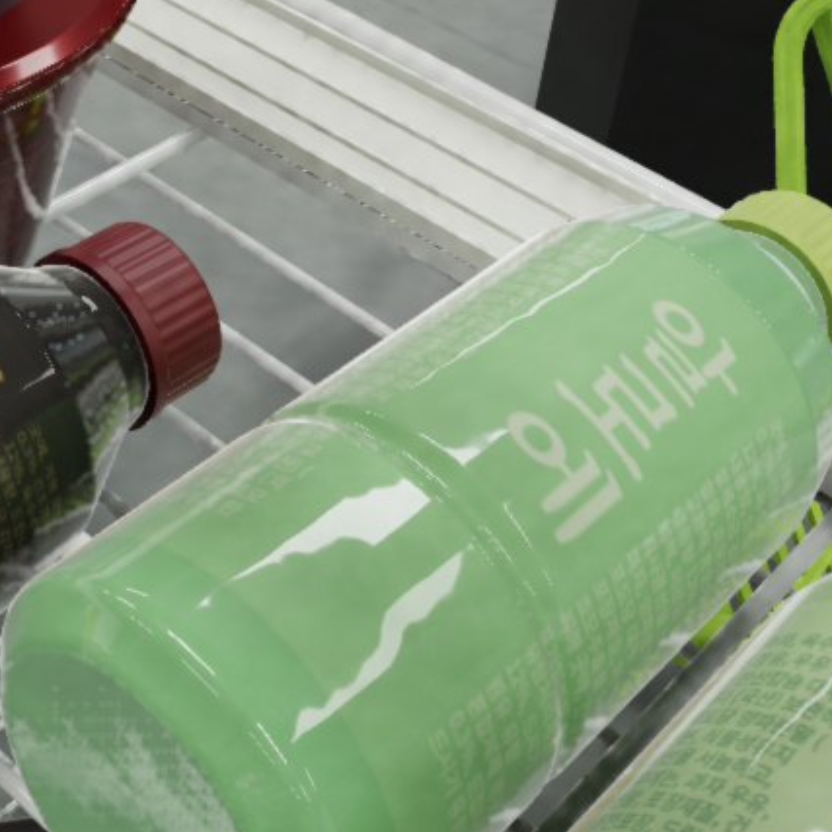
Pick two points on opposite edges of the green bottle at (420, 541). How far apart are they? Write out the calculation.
Real size ~ 5.9 cm
Edge pixels: (314, 386), (570, 761)
Size in the image = sqrt((570 - 314)**2 + (761 - 386)**2) = 454 px
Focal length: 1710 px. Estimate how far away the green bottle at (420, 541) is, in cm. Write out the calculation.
Distance from the camera = focal length * real size / size in the image = 1710 * 5.9 / 454 = 22.2 cm
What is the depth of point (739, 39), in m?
0.868
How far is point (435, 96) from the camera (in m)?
0.387
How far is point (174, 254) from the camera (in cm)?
27.8
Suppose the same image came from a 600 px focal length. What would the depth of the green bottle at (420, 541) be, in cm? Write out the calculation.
Distance from the camera = focal length * real size / size in the image = 600 * 5.9 / 454 = 7.8 cm
